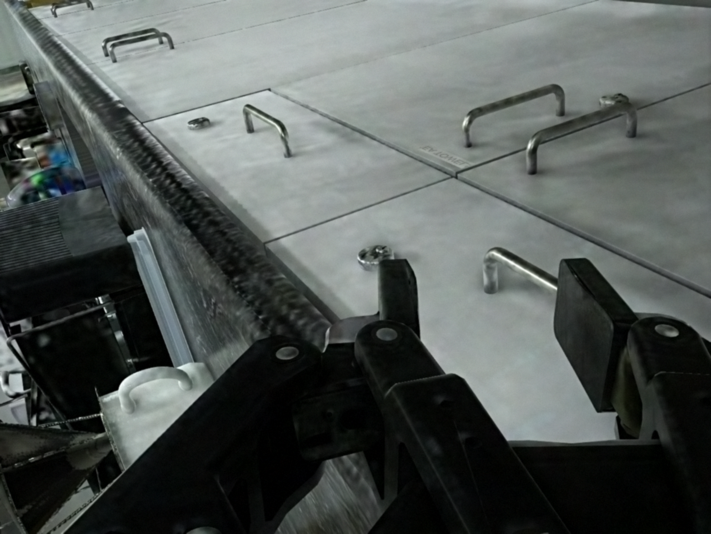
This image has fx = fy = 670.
Of the point at column 192, row 3 and the point at column 123, row 176, the camera is closer to the point at column 123, row 176.
The range from the camera to the plastic food tub lid seen at column 164, row 316 is 77.1cm.
Of the black box seen at column 75, row 265 and the wire stand seen at column 112, row 440, the more remote from the camera is the black box.
In this image, the depth of the point at column 427, row 201 is roughly 49.0cm.
In camera coordinates, the point at column 110, row 336 has a depth of 79.2cm.
Between the point at column 245, row 165 and the point at column 218, row 114, the one that lies farther from the camera is the point at column 218, row 114.
